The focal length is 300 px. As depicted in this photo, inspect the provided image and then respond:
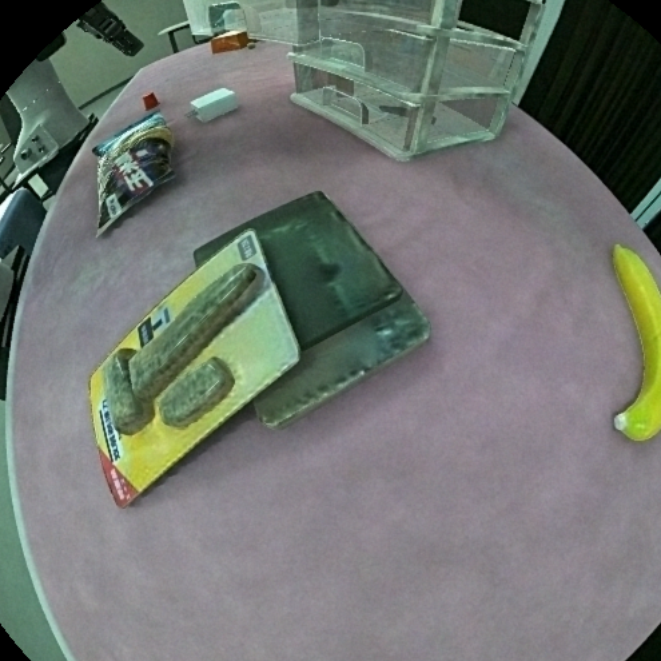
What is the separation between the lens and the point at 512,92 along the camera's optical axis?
8.50 inches

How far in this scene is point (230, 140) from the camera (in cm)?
28.1

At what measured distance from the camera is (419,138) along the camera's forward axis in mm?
227

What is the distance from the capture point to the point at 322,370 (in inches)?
5.81

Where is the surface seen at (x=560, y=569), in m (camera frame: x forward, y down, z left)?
(0.103, 0.142, -0.137)

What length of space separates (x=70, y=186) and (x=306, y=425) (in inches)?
19.23

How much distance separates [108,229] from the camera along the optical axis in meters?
0.238

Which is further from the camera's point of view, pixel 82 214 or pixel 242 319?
pixel 82 214

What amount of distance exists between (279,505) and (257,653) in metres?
0.099

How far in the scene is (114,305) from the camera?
0.646ft

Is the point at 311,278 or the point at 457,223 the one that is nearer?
the point at 311,278

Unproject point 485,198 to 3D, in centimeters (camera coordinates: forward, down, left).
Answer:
(22.5, -11.9, -13.1)

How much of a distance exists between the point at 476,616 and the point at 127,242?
14.77 inches

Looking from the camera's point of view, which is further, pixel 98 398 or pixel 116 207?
pixel 116 207

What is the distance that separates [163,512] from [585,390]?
278mm

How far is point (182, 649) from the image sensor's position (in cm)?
9.4

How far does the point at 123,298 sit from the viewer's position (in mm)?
199

